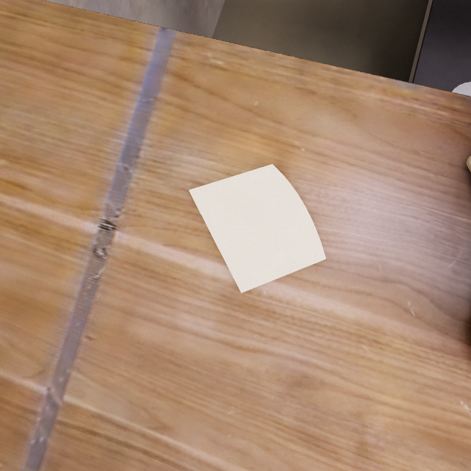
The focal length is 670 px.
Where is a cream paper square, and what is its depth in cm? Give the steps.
Position in the image: (269, 250)
Endpoints: (238, 174), (279, 277)
Size in the image = √((279 − 238)² + (277 − 174)²) = 111 px
Physical size ≈ 10.7 cm
Depth = focal length × physical size ÷ size in the image = 670 × 10.7 ÷ 111 = 64.6 cm
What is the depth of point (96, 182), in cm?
69.3
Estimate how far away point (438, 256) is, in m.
0.600
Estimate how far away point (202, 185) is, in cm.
66.3
